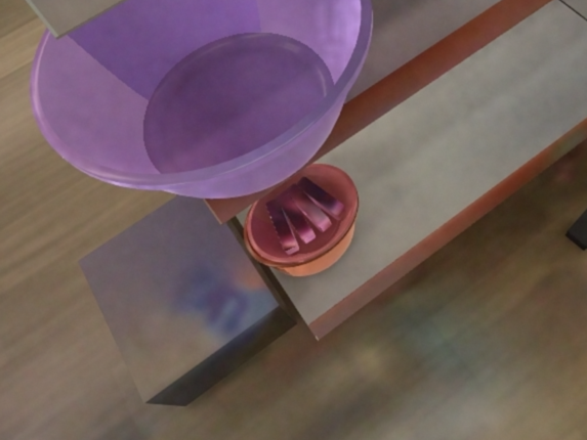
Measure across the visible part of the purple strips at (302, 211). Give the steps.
True span: about 11.2 cm
Endpoints: (275, 231), (328, 193)
Apparent span = sqrt((328 - 275)^2 + (231 - 193)^2) = 65 px
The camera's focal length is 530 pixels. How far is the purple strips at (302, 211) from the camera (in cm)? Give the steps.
Depth = focal length * true span / apparent span = 530 * 11.2 / 65 = 91.3 cm
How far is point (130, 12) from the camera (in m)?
0.568
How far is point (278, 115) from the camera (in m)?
0.573
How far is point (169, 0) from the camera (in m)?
0.587
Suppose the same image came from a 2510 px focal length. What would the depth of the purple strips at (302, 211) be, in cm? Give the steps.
Depth = focal length * true span / apparent span = 2510 * 11.2 / 65 = 432.5 cm
